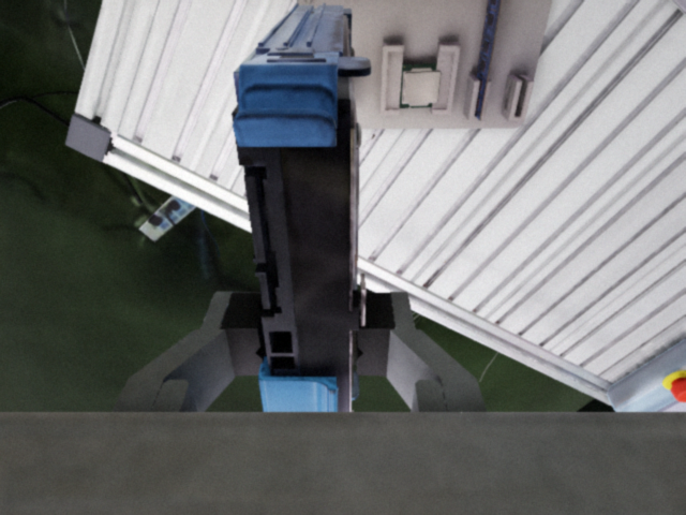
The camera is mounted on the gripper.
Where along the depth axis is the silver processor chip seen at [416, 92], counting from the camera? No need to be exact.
15 in
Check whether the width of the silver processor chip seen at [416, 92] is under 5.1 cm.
yes
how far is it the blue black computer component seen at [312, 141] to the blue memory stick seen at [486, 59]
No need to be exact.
14 in
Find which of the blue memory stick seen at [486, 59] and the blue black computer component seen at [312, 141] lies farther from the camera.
the blue memory stick
